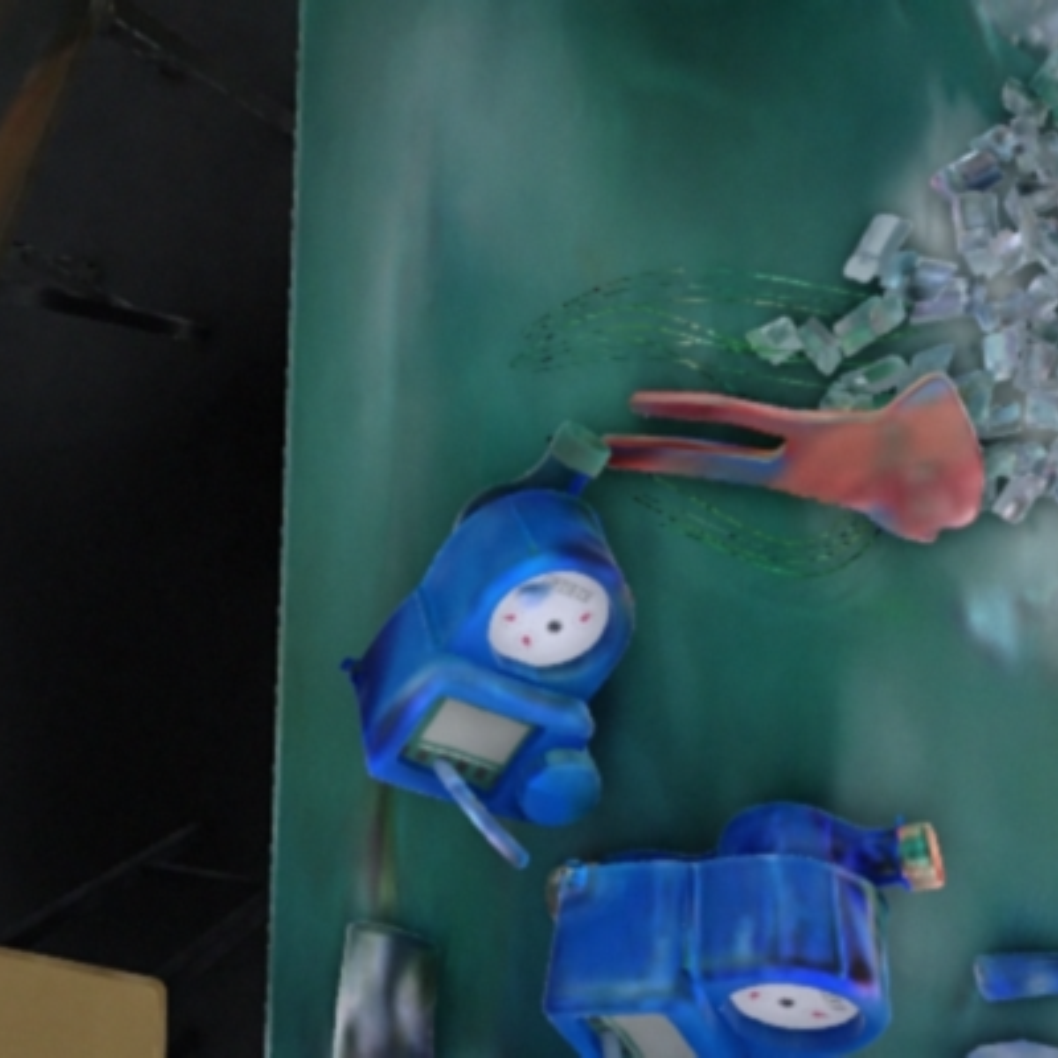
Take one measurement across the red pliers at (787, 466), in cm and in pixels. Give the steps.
True size ~ 14.6 cm
Endpoints: (669, 475), (980, 452)
Size in pixels = sqrt((980 - 669)**2 + (475 - 452)**2) = 312 px
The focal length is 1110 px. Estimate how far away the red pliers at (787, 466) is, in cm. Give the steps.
Distance from the camera = focal length * true size / size in pixels = 1110 * 14.6 / 312 = 51.9 cm
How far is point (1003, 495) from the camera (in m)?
0.54
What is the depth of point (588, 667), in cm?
53.6
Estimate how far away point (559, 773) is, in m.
0.53
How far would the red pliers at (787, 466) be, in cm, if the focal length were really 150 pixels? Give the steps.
Distance from the camera = focal length * true size / size in pixels = 150 * 14.6 / 312 = 7.0 cm
